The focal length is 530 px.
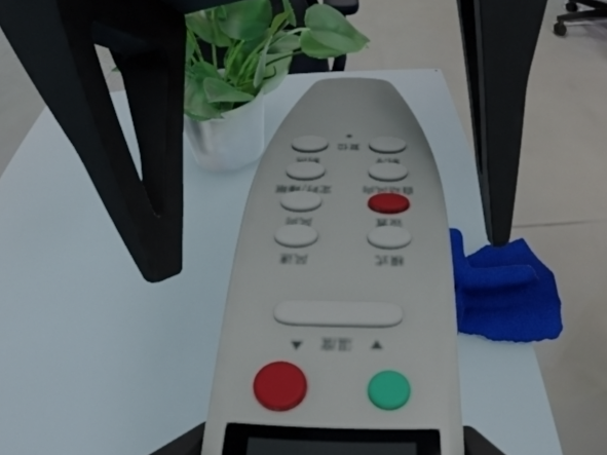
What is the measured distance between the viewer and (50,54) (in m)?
0.097

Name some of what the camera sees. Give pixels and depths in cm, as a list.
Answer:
- green plant (226, 107): 53.8 cm

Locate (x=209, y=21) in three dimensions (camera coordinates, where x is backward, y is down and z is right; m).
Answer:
(-0.511, -0.208, -0.100)

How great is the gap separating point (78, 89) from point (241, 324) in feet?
0.188

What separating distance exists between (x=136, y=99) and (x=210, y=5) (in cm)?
3.7

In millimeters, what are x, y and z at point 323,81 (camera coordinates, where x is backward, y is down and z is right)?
(-137, -38, 5)

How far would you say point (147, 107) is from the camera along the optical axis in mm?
136

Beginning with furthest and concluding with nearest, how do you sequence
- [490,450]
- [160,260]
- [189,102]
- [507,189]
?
1. [189,102]
2. [160,260]
3. [507,189]
4. [490,450]

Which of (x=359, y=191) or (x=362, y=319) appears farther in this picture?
(x=359, y=191)

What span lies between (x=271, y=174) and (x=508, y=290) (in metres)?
0.354

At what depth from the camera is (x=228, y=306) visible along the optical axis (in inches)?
3.54

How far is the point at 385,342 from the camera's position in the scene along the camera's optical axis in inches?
3.24

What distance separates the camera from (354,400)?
7.6 centimetres

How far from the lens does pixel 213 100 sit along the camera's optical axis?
467 mm

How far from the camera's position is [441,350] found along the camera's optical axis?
3.16 inches

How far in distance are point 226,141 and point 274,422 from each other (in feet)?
1.641

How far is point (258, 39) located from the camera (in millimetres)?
543

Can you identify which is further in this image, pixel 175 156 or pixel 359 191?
pixel 175 156
